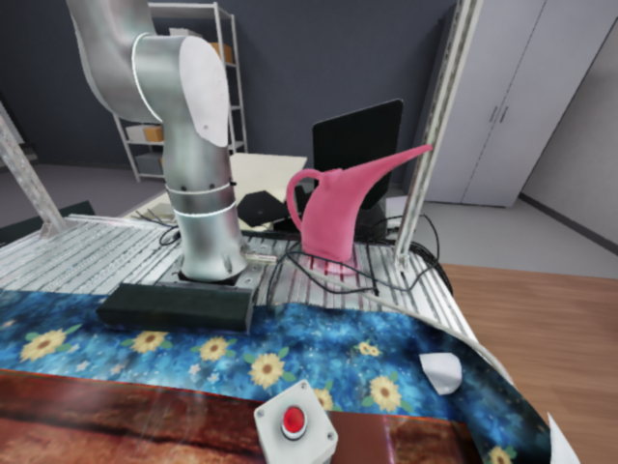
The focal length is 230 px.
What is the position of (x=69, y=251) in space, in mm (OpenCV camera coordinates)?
(-659, 54, 628)

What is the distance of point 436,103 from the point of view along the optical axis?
438mm

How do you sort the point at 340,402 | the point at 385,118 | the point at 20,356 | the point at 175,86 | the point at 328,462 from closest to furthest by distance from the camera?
the point at 328,462
the point at 175,86
the point at 340,402
the point at 20,356
the point at 385,118

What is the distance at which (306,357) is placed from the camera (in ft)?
1.328

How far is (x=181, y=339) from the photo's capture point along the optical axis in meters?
0.424

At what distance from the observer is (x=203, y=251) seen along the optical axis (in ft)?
1.576

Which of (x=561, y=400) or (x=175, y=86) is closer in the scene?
(x=175, y=86)

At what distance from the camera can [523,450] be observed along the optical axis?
270mm

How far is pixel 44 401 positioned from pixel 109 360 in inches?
3.07

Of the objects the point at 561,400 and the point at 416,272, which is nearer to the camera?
the point at 416,272

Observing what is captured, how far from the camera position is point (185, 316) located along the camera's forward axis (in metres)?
0.407

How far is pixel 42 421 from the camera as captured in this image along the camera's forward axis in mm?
314

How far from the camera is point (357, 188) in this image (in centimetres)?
52.4

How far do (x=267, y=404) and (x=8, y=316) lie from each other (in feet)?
1.881

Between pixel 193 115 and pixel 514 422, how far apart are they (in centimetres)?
60.8

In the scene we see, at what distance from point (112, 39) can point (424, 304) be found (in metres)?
0.705

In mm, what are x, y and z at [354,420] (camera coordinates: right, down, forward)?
(66, 271, 329)
